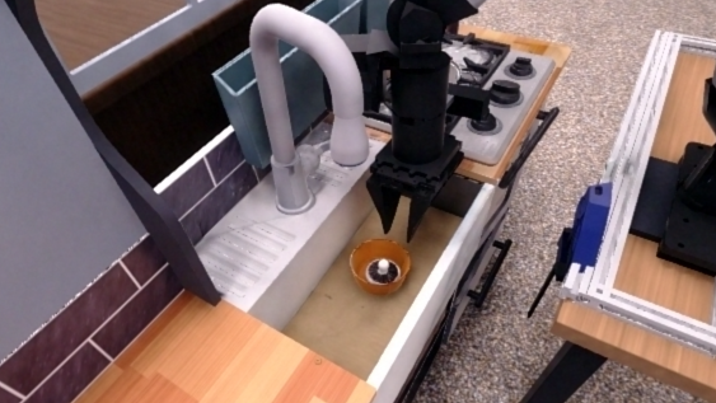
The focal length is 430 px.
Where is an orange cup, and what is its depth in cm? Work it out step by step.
Location: (366, 251)
Edge pixels: (359, 245), (400, 286)
Apparent size = sqrt((400 - 359)^2 + (286 - 245)^2) = 58 px
True size ≈ 8.1 cm
Distance = focal length * true size / apparent size = 430 * 8.1 / 58 = 60.1 cm
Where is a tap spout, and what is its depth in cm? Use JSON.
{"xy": [337, 68], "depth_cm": 33.2}
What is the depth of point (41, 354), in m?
0.363
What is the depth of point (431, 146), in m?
0.460
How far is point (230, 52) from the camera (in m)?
0.648
